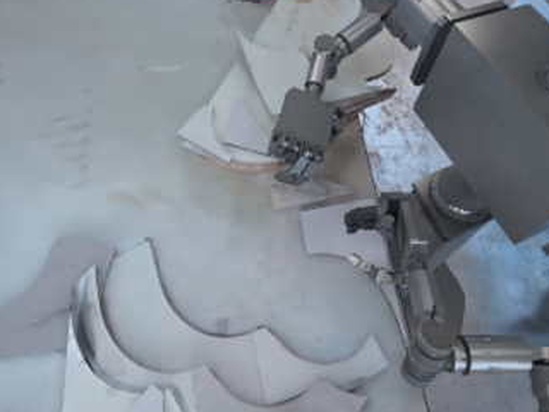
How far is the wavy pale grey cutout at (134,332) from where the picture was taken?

About 97.2 cm.

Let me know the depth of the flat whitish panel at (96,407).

About 89.5 cm.

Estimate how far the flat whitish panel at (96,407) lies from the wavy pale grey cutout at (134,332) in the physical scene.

About 14.9 cm.

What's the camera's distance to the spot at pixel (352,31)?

About 108.5 cm.

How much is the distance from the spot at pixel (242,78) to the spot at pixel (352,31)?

About 35.9 cm.

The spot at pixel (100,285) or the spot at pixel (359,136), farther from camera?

The spot at pixel (359,136).

